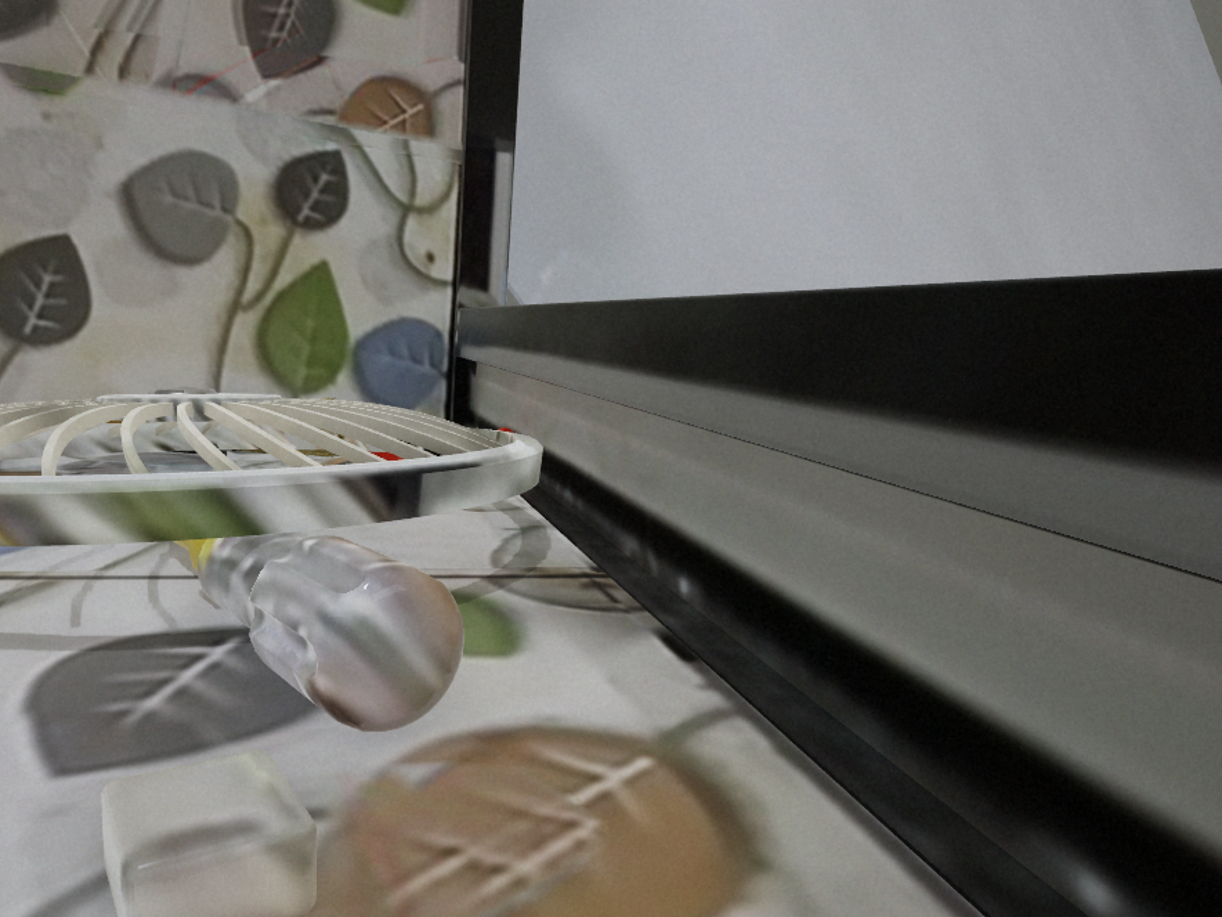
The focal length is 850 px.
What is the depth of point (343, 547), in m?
0.13
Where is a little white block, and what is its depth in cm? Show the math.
Location: (255, 841)
Edges: (107, 878), (316, 827)
Span in the image = √((316 − 107)² + (878 − 827)²) = 215 px
Physical span ≈ 1.9 cm
Depth = focal length × physical span / span in the image = 850 × 1.9 / 215 = 7.5 cm
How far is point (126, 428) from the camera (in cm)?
16.6
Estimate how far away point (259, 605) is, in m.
0.13
